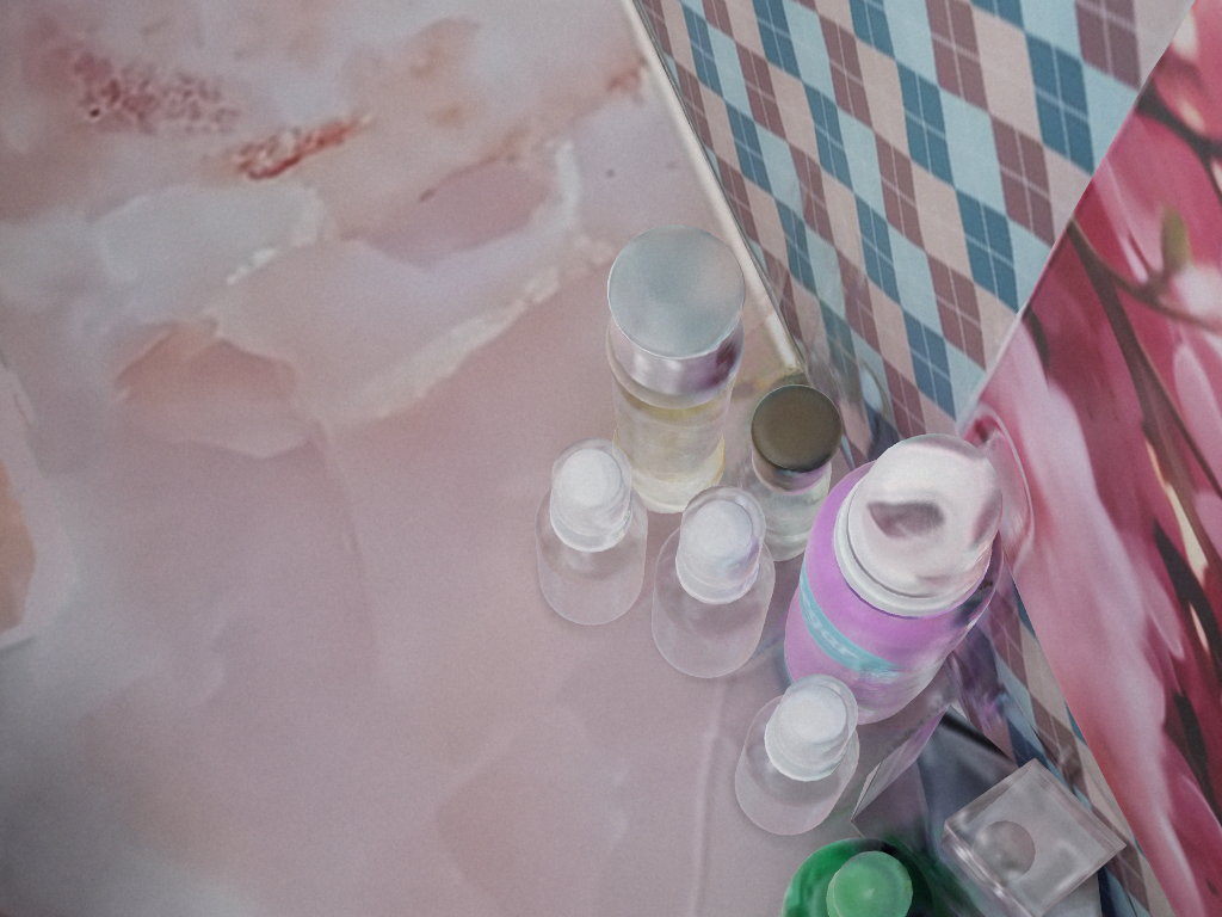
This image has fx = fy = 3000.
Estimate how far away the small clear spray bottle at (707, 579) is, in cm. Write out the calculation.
Real size ≈ 3.0 cm
Edges: (655, 569), (773, 593)
Apparent size = √((773 - 655)² + (593 - 569)²) = 120 px
Depth = focal length · real size / apparent size = 3000 · 3.0 / 120 = 75.0 cm
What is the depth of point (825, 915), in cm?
73.4
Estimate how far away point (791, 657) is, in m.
0.791
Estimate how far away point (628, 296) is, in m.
0.680
